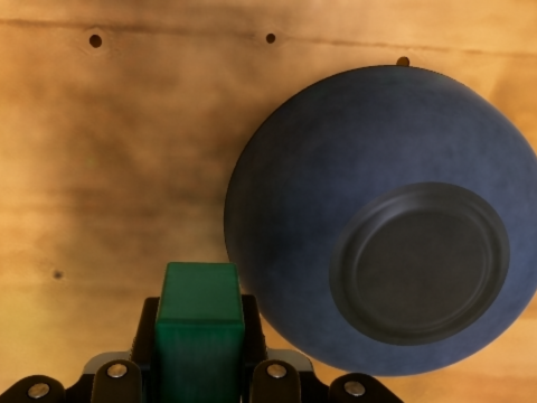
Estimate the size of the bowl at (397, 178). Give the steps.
Actual span: about 15.2 cm
Opposite edges: (276, 109), (501, 334)
Apparent span = sqrt((501 - 276)^2 + (334 - 109)^2) = 318 px
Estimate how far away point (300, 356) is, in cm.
13.6
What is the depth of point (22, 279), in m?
0.285
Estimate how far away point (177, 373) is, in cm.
14.0
